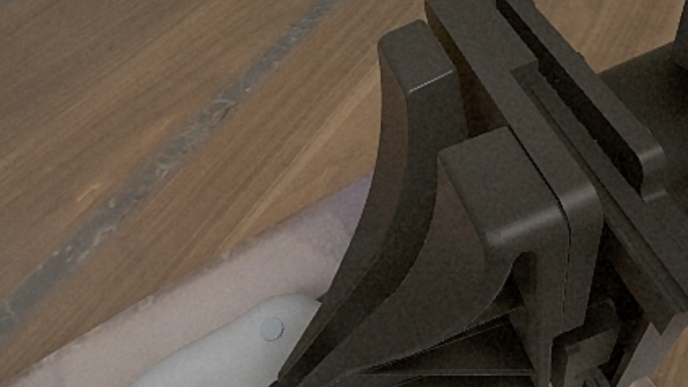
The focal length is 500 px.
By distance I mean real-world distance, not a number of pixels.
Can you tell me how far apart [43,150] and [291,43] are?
7.47 inches

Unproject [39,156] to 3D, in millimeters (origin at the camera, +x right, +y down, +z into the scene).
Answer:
(-201, -24, 361)

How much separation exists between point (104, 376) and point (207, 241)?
0.315ft

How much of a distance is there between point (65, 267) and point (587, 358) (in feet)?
0.961

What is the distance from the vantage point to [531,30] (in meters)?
0.087

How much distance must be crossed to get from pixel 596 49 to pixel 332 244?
0.268 meters

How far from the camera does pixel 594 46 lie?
36.9 centimetres

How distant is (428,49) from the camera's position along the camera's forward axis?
0.094 metres

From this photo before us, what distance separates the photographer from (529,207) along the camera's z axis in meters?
0.068

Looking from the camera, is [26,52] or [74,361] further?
[26,52]

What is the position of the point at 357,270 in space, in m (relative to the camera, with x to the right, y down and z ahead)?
(0.004, 0.020, 0.131)

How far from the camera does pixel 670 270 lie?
0.063m

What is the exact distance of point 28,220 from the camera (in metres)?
0.331

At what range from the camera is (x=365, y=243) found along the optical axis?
0.129 meters

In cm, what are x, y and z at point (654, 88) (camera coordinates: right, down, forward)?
(6.4, -2.2, 9.7)

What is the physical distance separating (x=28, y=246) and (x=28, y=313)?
0.045 metres

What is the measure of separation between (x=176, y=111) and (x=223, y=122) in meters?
0.038

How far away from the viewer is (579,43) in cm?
37.3

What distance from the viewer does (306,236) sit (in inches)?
9.98
